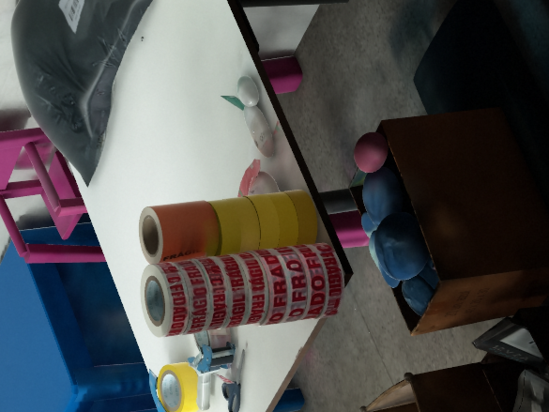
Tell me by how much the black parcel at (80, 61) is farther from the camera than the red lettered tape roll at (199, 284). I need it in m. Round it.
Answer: 1.0 meters
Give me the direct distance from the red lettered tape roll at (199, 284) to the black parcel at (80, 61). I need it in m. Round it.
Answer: 1.1 meters
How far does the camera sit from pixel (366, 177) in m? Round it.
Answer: 5.1 meters
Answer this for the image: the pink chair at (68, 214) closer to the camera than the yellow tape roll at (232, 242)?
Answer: no
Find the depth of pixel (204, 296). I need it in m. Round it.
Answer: 4.3 meters
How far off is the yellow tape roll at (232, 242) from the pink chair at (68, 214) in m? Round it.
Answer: 1.4 meters
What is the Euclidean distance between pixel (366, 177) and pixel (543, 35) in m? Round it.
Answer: 0.5 meters
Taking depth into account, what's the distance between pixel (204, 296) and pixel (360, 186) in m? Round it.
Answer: 0.9 meters
